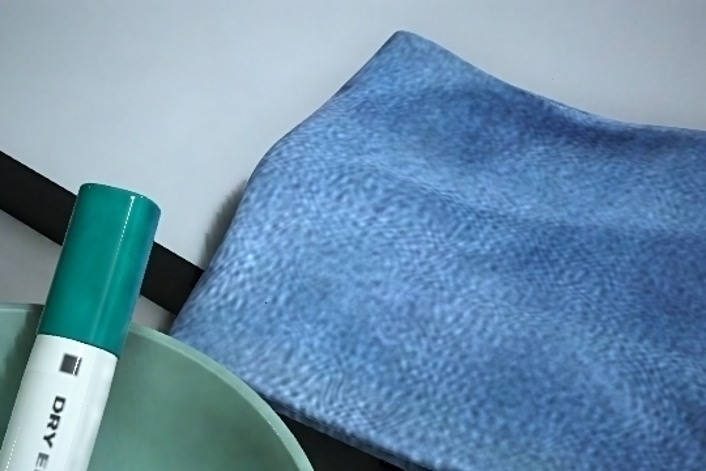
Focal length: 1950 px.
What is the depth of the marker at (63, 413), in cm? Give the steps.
Physical size: about 1.9 cm
Endpoints: (15, 399), (100, 425)
Size in pixels = sqrt((100 - 15)^2 + (425 - 399)^2) = 89 px
Distance = focal length * physical size / size in pixels = 1950 * 1.9 / 89 = 41.6 cm
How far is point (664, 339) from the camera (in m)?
0.48
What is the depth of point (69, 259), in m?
0.41
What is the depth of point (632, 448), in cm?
45.8
